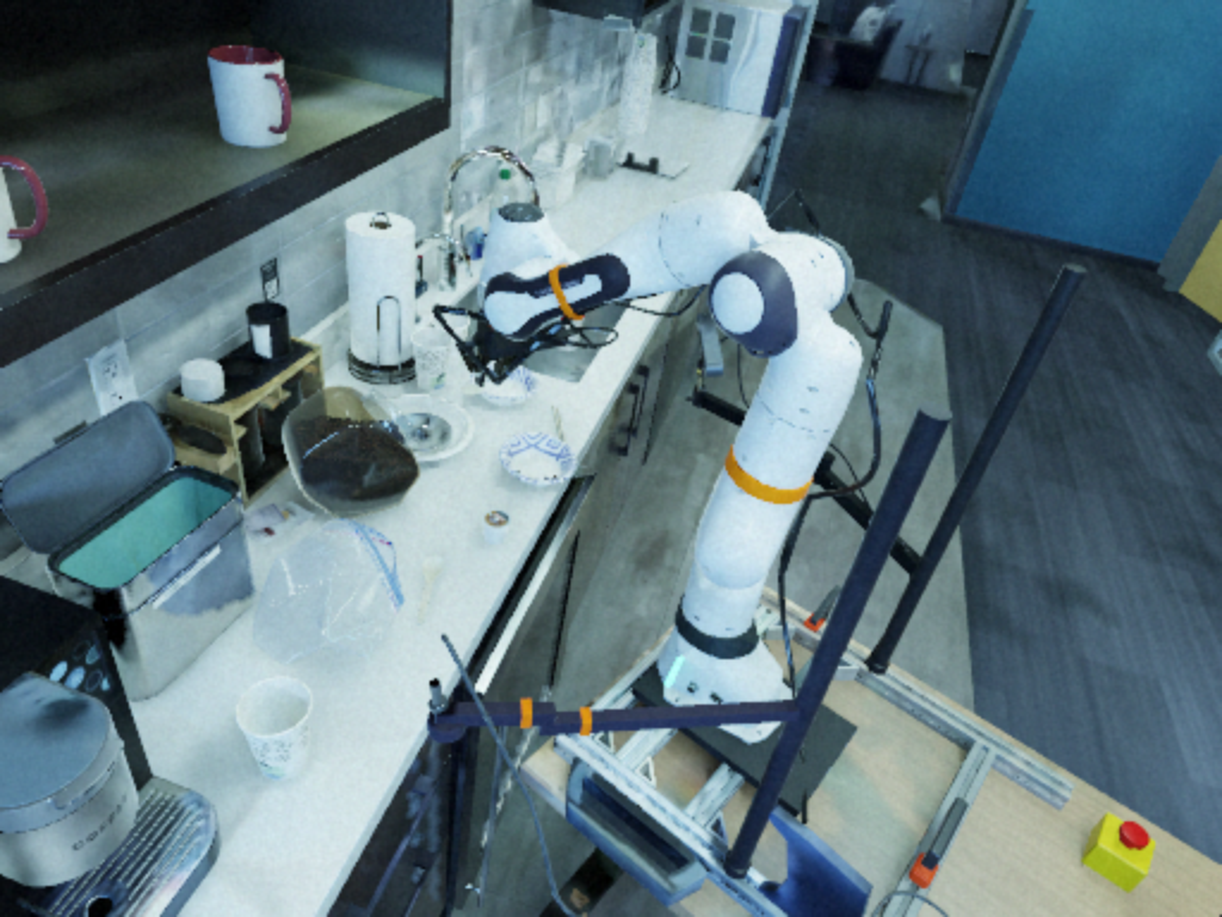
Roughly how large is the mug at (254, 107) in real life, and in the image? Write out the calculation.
Actual span ≈ 12.5 cm
Edges: (243, 45), (261, 147)
Span in the image = sqrt((261 - 243)^2 + (147 - 45)^2) = 104 px
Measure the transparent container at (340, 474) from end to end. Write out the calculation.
Actual span ≈ 23.3 cm
Edges: (322, 389), (383, 510)
Span in the image = sqrt((383 - 322)^2 + (510 - 389)^2) = 136 px
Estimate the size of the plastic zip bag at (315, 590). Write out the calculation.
Actual span ≈ 21.5 cm
Edges: (260, 594), (400, 585)
Span in the image = sqrt((400 - 260)^2 + (594 - 585)^2) = 140 px
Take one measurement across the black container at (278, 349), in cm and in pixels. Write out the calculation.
Actual span ≈ 11.0 cm
Edges: (270, 300), (270, 362)
Span in the image = 362 - 300 = 62 px
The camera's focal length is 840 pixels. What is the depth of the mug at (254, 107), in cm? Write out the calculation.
Depth = focal length * actual span / span in the image = 840 * 12.5 / 104 = 101.0 cm
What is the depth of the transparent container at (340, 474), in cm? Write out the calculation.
Depth = focal length * actual span / span in the image = 840 * 23.3 / 136 = 143.9 cm
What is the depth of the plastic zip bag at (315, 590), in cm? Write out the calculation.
Depth = focal length * actual span / span in the image = 840 * 21.5 / 140 = 129.0 cm
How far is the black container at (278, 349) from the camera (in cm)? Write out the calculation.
Depth = focal length * actual span / span in the image = 840 * 11.0 / 62 = 149.0 cm
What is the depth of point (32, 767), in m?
0.703
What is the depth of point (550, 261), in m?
1.227
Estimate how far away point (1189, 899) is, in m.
1.211
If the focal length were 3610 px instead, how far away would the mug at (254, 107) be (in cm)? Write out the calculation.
Depth = focal length * actual span / span in the image = 3610 * 12.5 / 104 = 433.9 cm
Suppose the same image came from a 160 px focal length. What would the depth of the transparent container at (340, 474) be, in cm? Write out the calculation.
Depth = focal length * actual span / span in the image = 160 * 23.3 / 136 = 27.4 cm
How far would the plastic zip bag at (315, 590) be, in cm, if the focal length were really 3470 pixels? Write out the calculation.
Depth = focal length * actual span / span in the image = 3470 * 21.5 / 140 = 532.9 cm
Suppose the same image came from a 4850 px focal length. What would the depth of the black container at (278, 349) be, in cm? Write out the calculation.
Depth = focal length * actual span / span in the image = 4850 * 11.0 / 62 = 860.5 cm
